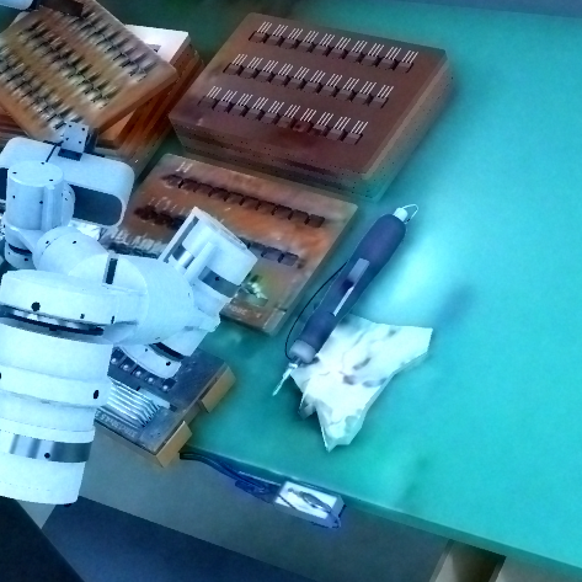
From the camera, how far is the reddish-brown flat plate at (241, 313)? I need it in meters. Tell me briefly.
Maybe 1.67 metres.

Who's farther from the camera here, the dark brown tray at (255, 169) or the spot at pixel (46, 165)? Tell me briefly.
the dark brown tray at (255, 169)

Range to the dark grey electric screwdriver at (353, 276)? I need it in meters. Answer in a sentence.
The camera is 1.62 metres from the dark grey electric screwdriver at (353, 276).

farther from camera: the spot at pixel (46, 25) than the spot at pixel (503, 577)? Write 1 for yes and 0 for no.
1

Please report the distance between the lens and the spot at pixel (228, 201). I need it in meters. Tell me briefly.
Around 1.80 metres.

